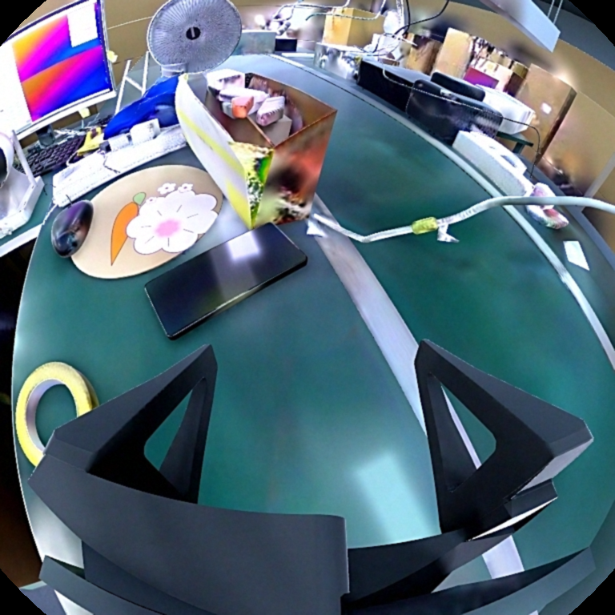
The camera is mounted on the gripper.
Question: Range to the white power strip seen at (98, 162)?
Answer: I'd say 31.7 centimetres.

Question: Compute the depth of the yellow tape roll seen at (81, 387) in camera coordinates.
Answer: Looks like 17.4 centimetres.

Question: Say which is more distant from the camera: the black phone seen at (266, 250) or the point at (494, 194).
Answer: That would be the point at (494, 194).

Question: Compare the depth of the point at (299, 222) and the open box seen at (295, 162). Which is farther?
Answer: The point at (299, 222) sits farther back.

